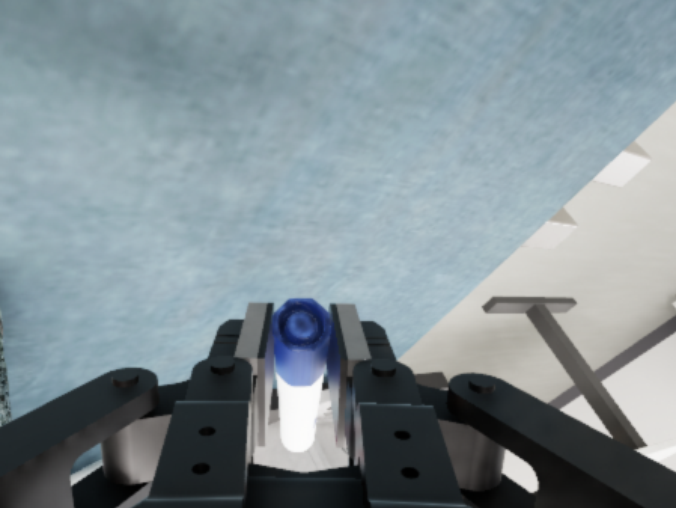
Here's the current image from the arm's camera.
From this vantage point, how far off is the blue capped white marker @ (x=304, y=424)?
Roughly 0.215 m from the viewpoint.
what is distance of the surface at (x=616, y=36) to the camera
It's 0.276 m away.
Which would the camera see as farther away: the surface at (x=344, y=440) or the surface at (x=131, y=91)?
Looks like the surface at (x=131, y=91).
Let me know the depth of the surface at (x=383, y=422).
0.090 m, roughly.
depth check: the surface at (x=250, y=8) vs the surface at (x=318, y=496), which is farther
the surface at (x=250, y=8)
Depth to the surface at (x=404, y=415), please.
Roughly 0.093 m.
